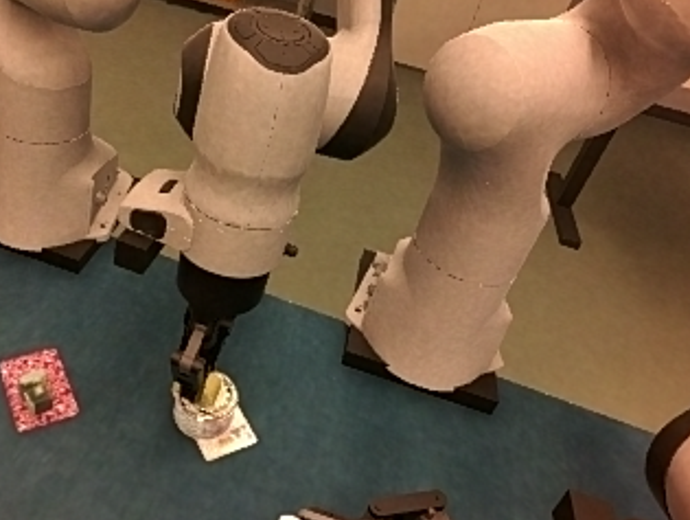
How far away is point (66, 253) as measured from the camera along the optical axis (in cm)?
68.6

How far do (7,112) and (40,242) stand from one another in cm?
16.4

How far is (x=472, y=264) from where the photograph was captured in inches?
24.55

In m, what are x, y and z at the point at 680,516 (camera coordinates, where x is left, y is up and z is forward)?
(-0.204, -0.157, 0.448)

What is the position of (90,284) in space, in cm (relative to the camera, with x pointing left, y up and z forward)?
(30.7, -2.9, 69.4)

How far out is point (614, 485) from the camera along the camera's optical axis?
71.1cm

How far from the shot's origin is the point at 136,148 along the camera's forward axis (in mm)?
2280

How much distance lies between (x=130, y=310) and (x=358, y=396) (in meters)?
0.274

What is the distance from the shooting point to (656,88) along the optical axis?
1.729ft

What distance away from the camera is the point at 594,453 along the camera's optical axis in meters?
0.738

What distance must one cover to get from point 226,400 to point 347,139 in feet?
0.909

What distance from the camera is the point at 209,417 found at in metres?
0.567

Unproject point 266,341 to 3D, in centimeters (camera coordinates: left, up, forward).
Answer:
(9.6, -9.1, 71.2)

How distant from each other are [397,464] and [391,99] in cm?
36.2

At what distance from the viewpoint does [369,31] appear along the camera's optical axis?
1.560 feet

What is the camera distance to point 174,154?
7.604 ft
